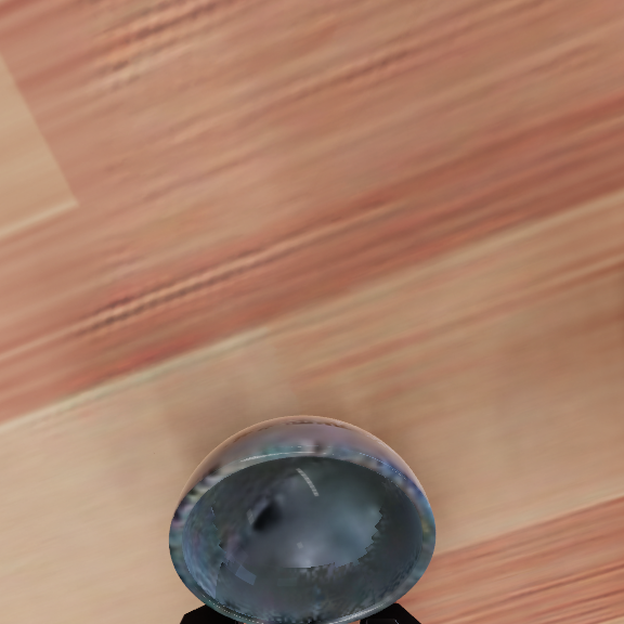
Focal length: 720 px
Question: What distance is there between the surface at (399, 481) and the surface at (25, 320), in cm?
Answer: 7.1

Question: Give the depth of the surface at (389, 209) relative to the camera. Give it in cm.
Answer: 11.9

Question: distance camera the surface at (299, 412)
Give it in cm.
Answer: 13.1

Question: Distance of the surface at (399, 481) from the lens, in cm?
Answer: 9.3

